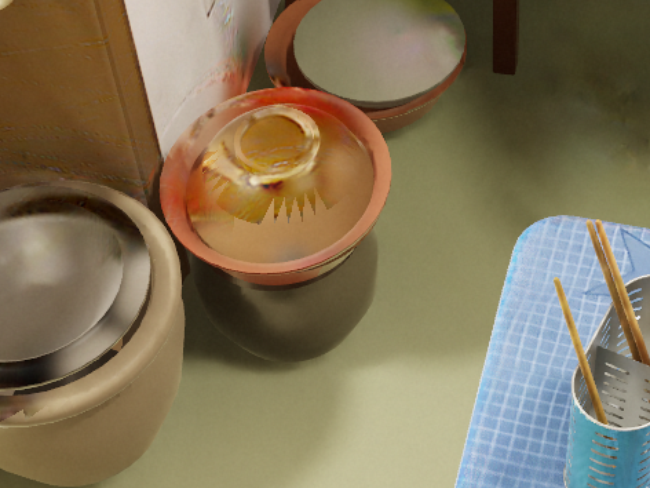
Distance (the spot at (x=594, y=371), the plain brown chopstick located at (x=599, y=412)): 4.8 centimetres.
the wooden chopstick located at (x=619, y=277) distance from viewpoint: 116.7 centimetres.
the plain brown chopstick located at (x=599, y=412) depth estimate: 119.2 centimetres.
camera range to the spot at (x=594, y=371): 123.0 centimetres.
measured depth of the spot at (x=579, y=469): 120.7 centimetres.
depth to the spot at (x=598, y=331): 118.2 centimetres.
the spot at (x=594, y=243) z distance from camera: 114.2 centimetres.
